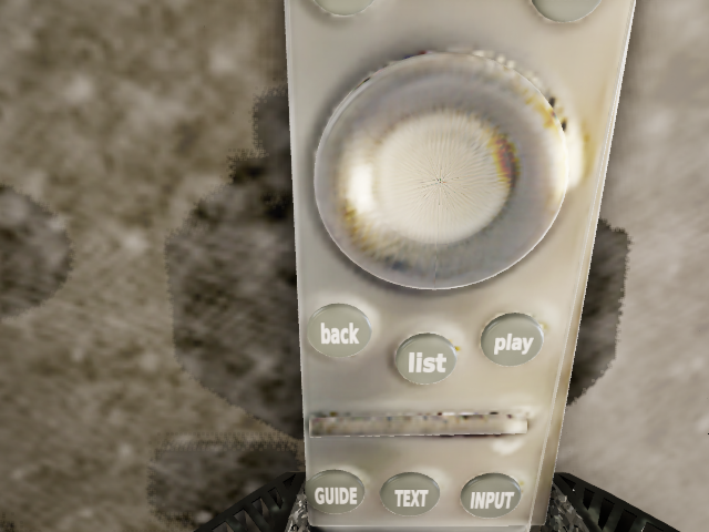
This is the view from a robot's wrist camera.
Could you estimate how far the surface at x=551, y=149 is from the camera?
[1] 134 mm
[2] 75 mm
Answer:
2
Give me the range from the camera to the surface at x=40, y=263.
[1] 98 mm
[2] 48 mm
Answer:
1
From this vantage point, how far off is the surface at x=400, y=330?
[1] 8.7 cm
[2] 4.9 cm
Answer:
1
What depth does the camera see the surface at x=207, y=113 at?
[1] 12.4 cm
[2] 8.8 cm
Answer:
2
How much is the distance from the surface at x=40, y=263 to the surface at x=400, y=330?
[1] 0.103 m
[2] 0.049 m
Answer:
2
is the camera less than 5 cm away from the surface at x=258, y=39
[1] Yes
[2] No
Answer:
2
